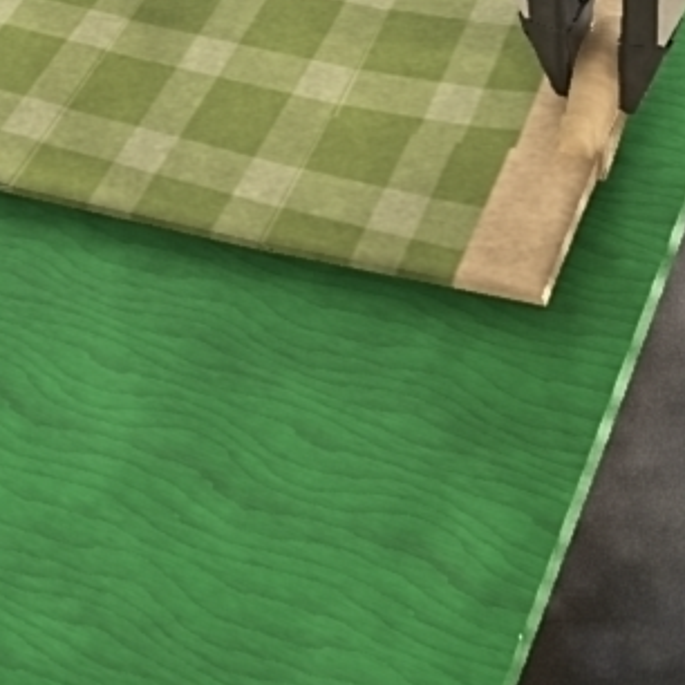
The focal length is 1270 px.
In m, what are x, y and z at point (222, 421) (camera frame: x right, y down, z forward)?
(-0.031, 0.021, 0.332)

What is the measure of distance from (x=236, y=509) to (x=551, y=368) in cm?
8.8

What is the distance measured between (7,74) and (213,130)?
0.250ft

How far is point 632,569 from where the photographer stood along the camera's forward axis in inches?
14.75

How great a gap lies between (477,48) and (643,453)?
0.134 metres

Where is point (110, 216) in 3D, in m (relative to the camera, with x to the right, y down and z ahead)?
(-0.069, -0.037, 0.375)

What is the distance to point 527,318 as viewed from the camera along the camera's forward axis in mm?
335

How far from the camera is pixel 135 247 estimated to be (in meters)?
0.367

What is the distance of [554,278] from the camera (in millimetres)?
330

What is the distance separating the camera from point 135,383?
1.123ft

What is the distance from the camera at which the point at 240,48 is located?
1.286 ft

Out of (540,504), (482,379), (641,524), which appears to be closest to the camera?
(540,504)

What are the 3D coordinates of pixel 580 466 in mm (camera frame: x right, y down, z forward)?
(58, 30, 310)

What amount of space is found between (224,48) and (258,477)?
14.5cm

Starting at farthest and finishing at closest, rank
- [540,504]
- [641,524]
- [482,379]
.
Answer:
1. [641,524]
2. [482,379]
3. [540,504]

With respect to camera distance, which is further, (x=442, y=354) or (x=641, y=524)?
(x=641, y=524)

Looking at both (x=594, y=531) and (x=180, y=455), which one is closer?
(x=180, y=455)

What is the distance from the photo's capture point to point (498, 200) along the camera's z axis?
34.4 centimetres

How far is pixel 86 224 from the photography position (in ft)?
1.229

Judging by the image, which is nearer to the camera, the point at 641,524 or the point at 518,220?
the point at 518,220

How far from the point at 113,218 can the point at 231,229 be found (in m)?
0.042

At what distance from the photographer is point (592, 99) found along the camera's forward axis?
0.336 m

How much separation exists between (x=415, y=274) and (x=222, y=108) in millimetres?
87
